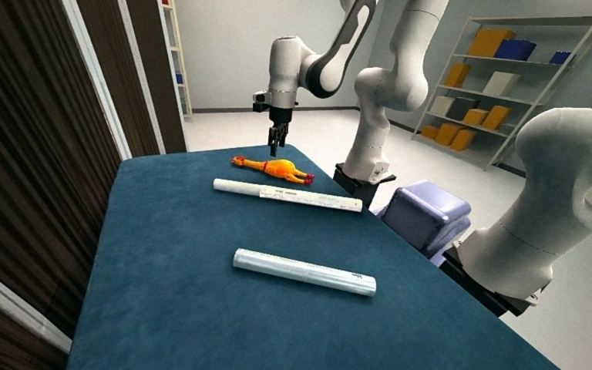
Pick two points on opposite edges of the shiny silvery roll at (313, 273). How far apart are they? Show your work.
Physical size ≈ 30.2 cm
Endpoints: (234, 256), (376, 287)
Size in pixels = sqrt((376 - 234)^2 + (287 - 256)^2) = 145 px
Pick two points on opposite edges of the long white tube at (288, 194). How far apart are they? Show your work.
Physical size ≈ 47.9 cm
Endpoints: (213, 183), (362, 206)
Size in pixels = sqrt((362 - 213)^2 + (206 - 183)^2) = 151 px
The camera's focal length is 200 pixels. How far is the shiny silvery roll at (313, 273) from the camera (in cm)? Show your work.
Depth = focal length * physical size / size in pixels = 200 * 30.2 / 145 = 41.7 cm
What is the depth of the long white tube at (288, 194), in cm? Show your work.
Depth = focal length * physical size / size in pixels = 200 * 47.9 / 151 = 63.4 cm
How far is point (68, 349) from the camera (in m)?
0.528
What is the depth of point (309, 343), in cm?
34.8
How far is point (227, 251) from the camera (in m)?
0.476
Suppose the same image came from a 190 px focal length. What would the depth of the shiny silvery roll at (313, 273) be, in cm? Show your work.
Depth = focal length * physical size / size in pixels = 190 * 30.2 / 145 = 39.6 cm
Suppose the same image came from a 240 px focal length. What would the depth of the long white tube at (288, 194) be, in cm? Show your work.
Depth = focal length * physical size / size in pixels = 240 * 47.9 / 151 = 76.1 cm
